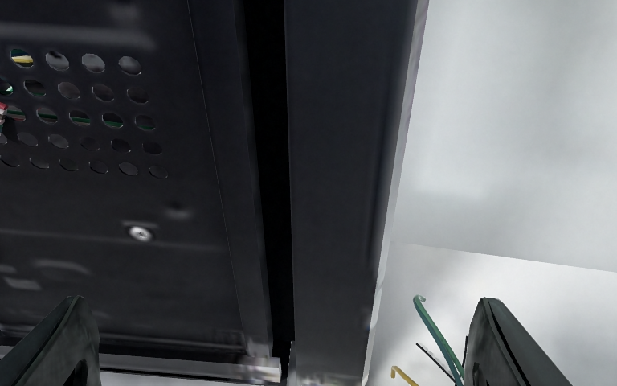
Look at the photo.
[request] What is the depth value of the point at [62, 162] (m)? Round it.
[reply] About 0.30 meters.
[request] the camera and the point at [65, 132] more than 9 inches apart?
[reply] No
